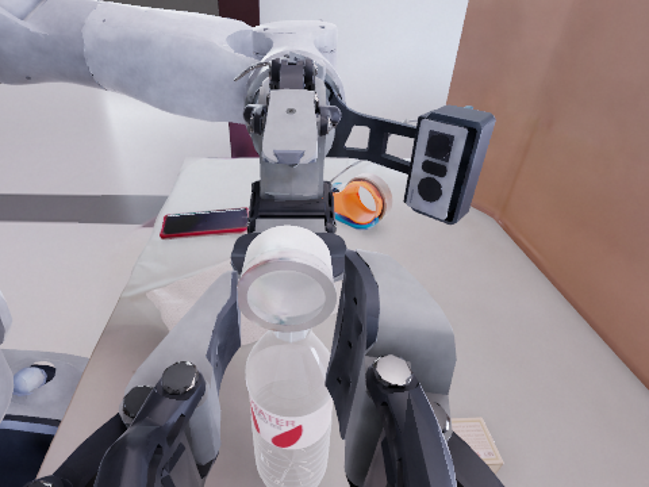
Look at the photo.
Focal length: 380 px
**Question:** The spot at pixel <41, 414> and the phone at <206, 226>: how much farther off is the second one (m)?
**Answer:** 0.196

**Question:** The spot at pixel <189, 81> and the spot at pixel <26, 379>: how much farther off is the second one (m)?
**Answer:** 0.188

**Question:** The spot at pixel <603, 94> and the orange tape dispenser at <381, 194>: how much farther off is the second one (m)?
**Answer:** 0.148

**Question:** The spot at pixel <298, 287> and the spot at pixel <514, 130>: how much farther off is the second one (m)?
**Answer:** 0.571

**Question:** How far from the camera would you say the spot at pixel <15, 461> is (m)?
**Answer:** 0.514

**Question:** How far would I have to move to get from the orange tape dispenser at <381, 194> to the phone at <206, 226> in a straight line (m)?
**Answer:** 0.330

